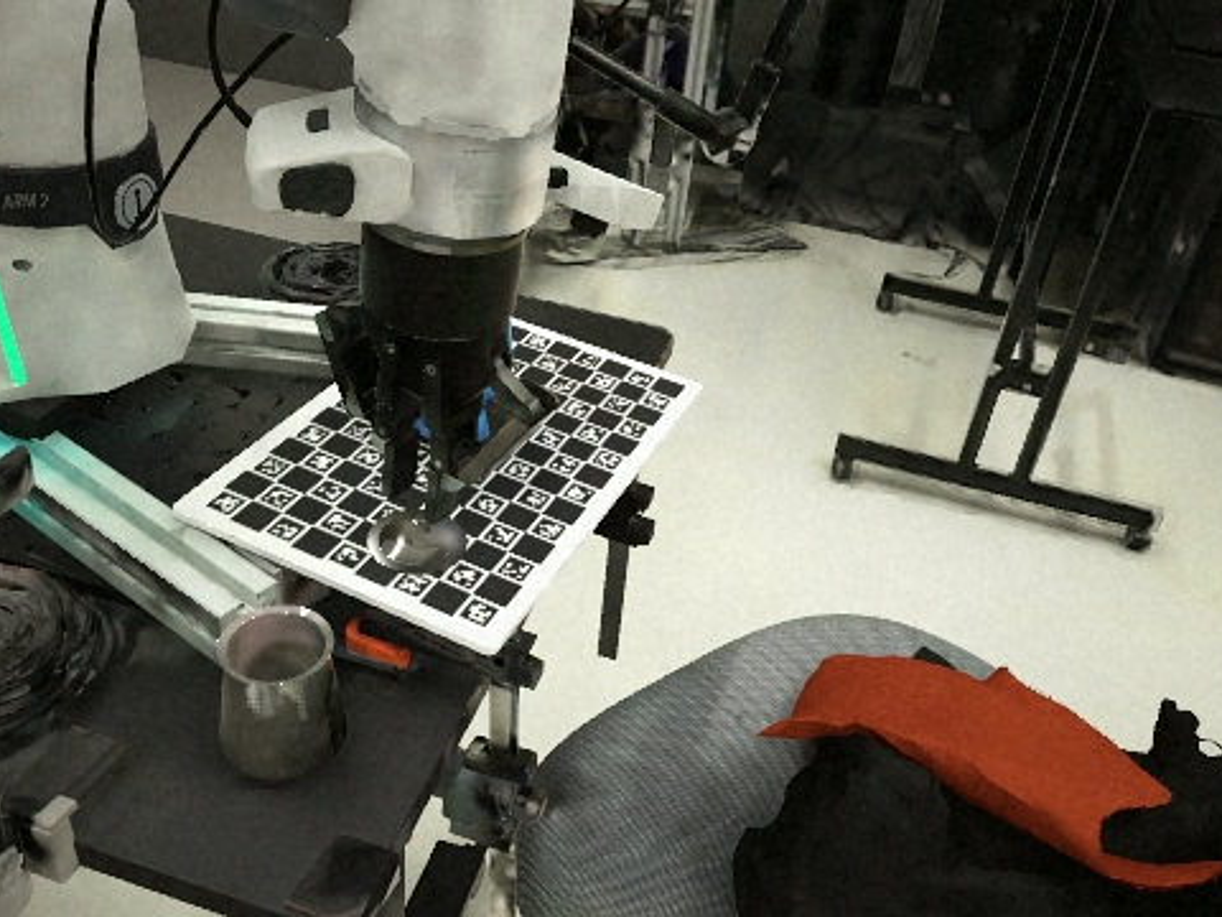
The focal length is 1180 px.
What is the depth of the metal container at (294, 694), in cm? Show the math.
Physical span ≈ 8.5 cm
Edge pixels: (279, 606), (284, 781)
Span in the image = √((284 − 279)² + (781 − 606)²) = 175 px
Depth = focal length × physical span / span in the image = 1180 × 8.5 / 175 = 57.3 cm
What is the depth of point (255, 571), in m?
0.630
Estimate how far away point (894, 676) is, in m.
0.893
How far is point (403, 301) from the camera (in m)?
0.530
